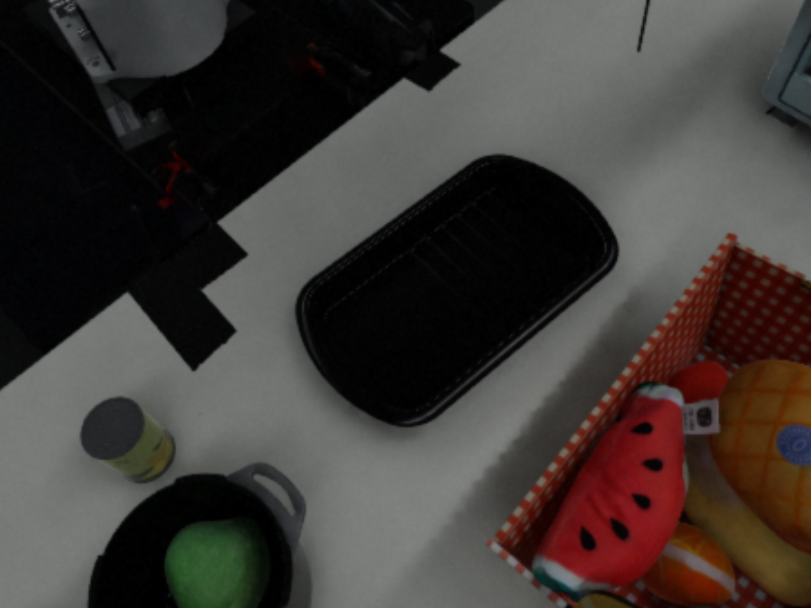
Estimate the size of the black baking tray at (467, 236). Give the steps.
Physical size ≈ 25.8 cm
Opposite edges: (329, 385), (571, 183)
Size in pixels = √((571 - 329)² + (385 - 183)²) = 315 px
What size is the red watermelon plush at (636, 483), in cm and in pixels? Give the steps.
Physical size ≈ 12.8 cm
Opposite edges: (573, 600), (682, 399)
Size in pixels = √((682 - 573)² + (600 - 399)²) = 229 px
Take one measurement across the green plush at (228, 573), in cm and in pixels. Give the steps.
Physical size ≈ 6.5 cm
Opposite edges: (164, 573), (269, 573)
Size in pixels = 269 - 164 = 105 px
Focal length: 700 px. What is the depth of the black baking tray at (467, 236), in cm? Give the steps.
Distance from the camera = focal length · physical size / size in pixels = 700 · 25.8 / 315 = 57.3 cm
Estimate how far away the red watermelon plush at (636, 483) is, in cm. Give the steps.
Distance from the camera = focal length · physical size / size in pixels = 700 · 12.8 / 229 = 39.1 cm
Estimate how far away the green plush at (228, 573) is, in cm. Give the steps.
Distance from the camera = focal length · physical size / size in pixels = 700 · 6.5 / 105 = 43.3 cm
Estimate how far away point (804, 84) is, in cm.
56.0
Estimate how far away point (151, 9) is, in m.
0.681
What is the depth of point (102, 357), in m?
0.575
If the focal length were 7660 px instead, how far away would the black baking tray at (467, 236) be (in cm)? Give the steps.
Distance from the camera = focal length · physical size / size in pixels = 7660 · 25.8 / 315 = 627.4 cm
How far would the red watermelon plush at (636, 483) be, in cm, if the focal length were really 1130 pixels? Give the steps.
Distance from the camera = focal length · physical size / size in pixels = 1130 · 12.8 / 229 = 63.2 cm
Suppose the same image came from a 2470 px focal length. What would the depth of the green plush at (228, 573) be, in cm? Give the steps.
Distance from the camera = focal length · physical size / size in pixels = 2470 · 6.5 / 105 = 152.9 cm
